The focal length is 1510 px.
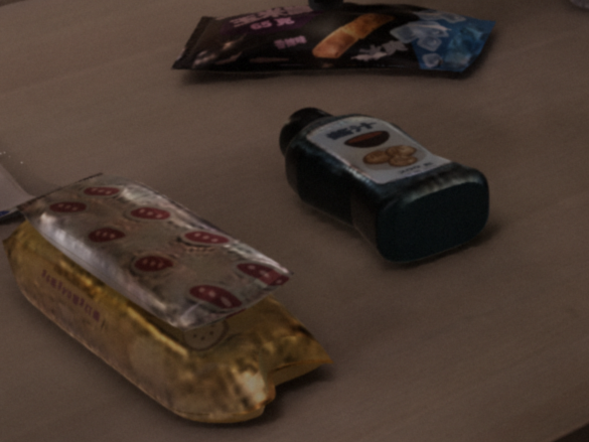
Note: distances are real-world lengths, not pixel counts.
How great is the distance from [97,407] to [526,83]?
40.7 cm

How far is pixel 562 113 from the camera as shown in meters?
0.902

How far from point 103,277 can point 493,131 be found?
30.5 cm

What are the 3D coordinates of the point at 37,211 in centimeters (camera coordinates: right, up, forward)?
(-12.2, 0.4, 71.6)

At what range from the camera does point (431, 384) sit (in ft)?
2.147

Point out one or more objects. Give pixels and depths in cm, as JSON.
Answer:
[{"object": "dark purple snack pack", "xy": [260, 39], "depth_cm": 98.8}, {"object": "dark bottle", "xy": [374, 170], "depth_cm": 76.0}]

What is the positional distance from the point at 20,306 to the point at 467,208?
22.6 cm

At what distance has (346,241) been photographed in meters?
0.778

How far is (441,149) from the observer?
34.24 inches

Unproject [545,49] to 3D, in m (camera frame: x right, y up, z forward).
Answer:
(0.166, 0.113, 0.997)

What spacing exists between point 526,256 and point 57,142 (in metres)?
0.320

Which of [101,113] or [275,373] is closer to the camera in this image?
[275,373]

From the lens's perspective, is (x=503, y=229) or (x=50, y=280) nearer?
(x=50, y=280)

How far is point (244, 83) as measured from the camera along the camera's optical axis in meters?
0.987

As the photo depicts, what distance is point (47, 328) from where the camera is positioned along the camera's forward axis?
722 millimetres

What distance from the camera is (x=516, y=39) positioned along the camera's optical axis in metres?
1.018

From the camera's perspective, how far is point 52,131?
3.083 ft

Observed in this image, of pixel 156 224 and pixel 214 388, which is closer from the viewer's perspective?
pixel 214 388
